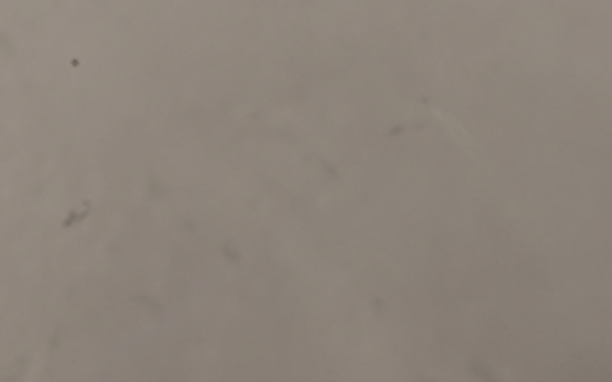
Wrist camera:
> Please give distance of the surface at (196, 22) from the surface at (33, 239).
5.0 centimeters
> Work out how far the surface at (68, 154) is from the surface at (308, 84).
4.2 centimeters
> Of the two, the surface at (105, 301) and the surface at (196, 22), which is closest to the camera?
The surface at (105, 301)
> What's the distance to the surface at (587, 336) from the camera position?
19.0 centimeters
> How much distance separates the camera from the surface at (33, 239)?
18.5 centimeters
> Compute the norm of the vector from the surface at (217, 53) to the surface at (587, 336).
7.5 centimeters
